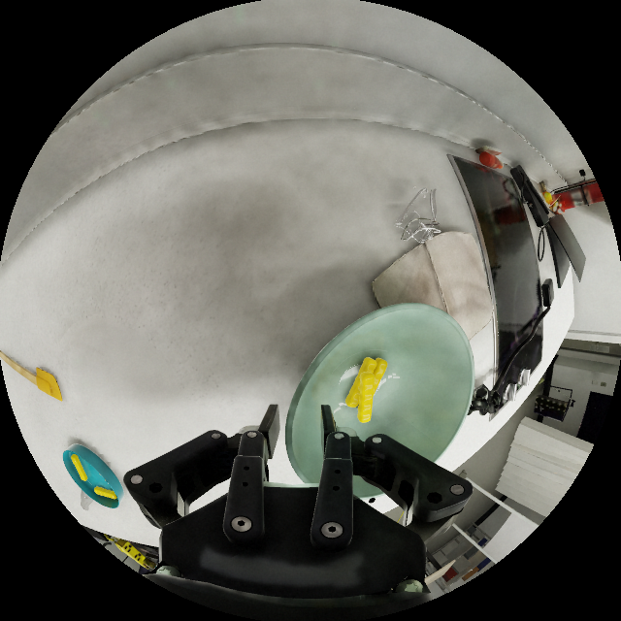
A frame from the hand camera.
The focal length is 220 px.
the spot at pixel (163, 421) distance from viewpoint (cm) = 17.3
camera range to the spot at pixel (170, 461) (cm) = 6.2
distance from camera to the spot at pixel (104, 274) (cm) = 15.5
extra depth of the spot at pixel (408, 161) over the spot at pixel (212, 260) (cm) = 4.4
range to the spot at pixel (184, 399) (cm) = 17.9
the spot at pixel (245, 530) range from camera (cm) = 3.5
